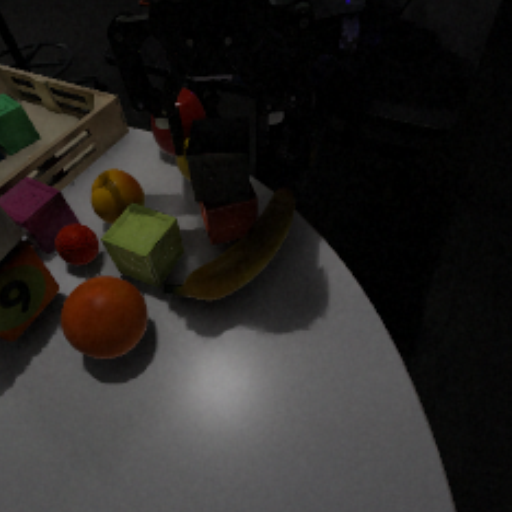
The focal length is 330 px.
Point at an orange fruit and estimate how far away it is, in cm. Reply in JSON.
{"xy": [106, 320], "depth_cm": 25.3}
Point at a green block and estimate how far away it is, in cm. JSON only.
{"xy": [143, 233], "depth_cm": 31.4}
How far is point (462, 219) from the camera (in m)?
1.286
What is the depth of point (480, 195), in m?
1.343
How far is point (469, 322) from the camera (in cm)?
106.4
